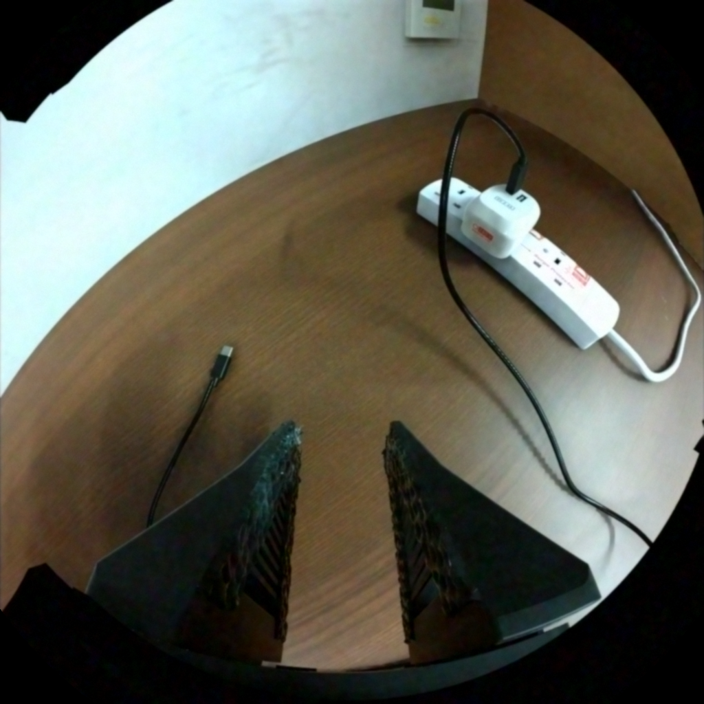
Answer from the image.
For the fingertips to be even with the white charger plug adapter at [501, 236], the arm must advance 128 mm.
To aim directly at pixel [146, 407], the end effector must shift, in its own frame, down.
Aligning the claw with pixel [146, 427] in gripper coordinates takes 153 mm left and 70 mm down.
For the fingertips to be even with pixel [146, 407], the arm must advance 80 mm.
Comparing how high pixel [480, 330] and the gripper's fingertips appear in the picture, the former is higher.
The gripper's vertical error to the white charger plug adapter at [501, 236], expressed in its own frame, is 53 mm up.
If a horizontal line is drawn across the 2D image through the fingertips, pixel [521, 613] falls below it.
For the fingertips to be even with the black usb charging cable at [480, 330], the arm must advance 81 mm.
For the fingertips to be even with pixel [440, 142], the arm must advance 354 mm.
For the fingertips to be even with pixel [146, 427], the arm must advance 66 mm.
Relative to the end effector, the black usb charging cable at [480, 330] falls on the right.
